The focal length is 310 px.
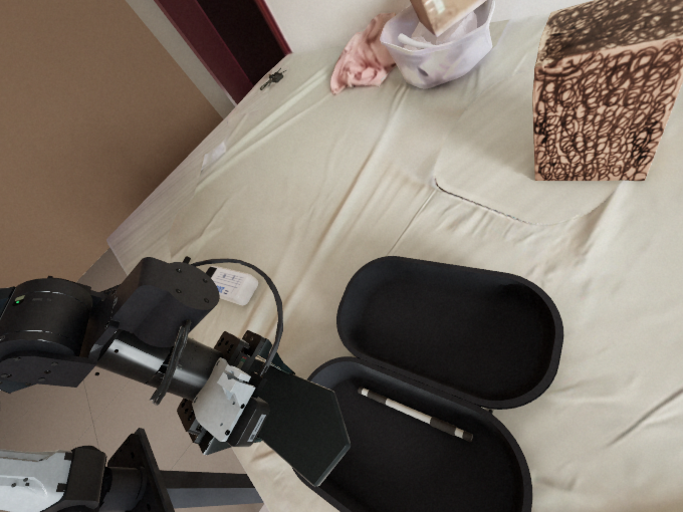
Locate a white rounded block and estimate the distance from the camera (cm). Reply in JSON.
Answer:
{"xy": [235, 287], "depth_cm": 68.0}

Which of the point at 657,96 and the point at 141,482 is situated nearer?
the point at 657,96

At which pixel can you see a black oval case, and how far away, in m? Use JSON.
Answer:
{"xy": [447, 325], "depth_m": 0.456}

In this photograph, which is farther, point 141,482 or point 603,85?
point 141,482

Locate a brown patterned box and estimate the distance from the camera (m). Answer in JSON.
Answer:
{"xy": [654, 33], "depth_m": 0.343}

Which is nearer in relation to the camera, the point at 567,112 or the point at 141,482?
the point at 567,112

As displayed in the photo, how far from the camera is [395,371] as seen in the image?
41.5 cm

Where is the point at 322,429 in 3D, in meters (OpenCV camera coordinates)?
(-0.020, 0.195, 0.344)

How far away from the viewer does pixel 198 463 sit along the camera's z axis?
3.657 feet

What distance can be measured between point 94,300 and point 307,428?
258 millimetres

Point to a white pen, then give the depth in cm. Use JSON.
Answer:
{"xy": [453, 432], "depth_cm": 37.7}

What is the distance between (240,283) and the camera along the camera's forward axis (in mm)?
680

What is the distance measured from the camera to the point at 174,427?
1255mm

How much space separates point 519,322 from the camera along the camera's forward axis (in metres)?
0.413

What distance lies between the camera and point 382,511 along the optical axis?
1.208ft

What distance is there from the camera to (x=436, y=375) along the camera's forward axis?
0.429 m

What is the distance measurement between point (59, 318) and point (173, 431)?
50.46 inches

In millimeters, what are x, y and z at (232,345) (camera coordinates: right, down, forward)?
(-122, 101, 346)

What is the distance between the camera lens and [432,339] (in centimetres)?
45.6

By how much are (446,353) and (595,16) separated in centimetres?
46.3

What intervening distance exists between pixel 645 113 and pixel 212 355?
0.593m
